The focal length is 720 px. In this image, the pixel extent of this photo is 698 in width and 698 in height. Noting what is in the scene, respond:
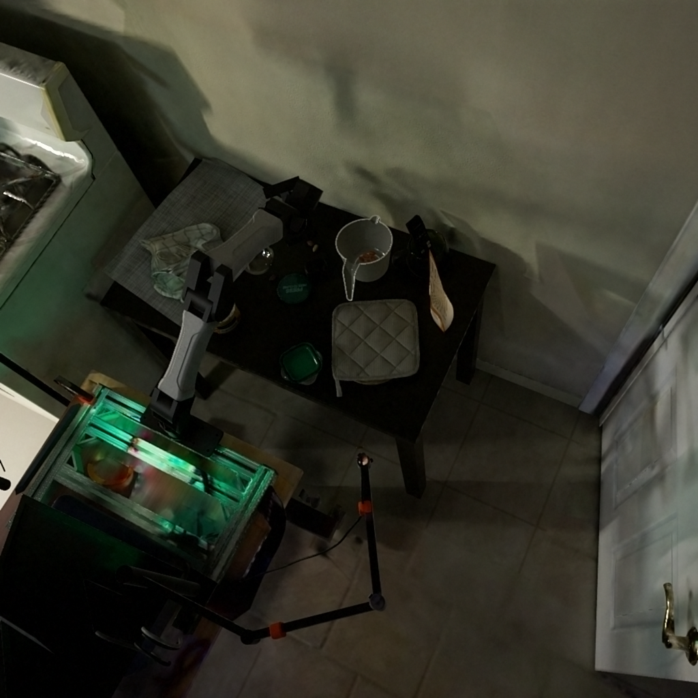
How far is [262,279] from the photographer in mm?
1855

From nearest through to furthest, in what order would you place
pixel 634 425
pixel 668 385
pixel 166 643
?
1. pixel 166 643
2. pixel 668 385
3. pixel 634 425

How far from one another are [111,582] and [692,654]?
3.646 ft

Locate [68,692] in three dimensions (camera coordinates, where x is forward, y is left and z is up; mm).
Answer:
(1392, 544, -667)

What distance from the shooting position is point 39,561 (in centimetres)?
149.9

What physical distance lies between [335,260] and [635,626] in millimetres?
1157

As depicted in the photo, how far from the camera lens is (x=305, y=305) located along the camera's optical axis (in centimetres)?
181.2

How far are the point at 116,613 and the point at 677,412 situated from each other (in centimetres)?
122.8

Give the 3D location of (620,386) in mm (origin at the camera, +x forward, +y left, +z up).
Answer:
(2071, -783, -109)

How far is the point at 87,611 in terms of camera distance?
4.752 feet

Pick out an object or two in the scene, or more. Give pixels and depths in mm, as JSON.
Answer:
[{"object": "orange snack pouch", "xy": [443, 308], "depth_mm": 1680}, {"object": "grey quilted pot holder", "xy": [362, 354], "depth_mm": 1719}, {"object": "green lid", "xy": [300, 360], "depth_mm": 1713}, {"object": "green disc", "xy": [296, 288], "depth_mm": 1825}, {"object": "clear plastic jug", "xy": [354, 238], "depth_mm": 1804}]

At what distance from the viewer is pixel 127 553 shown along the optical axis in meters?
1.483

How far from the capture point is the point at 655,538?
162.0 centimetres

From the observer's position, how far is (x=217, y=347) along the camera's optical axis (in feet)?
5.881

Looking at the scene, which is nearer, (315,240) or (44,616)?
(44,616)

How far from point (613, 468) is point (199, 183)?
1452mm

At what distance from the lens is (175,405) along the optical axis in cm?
153.4

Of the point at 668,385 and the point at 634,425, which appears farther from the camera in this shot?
the point at 634,425
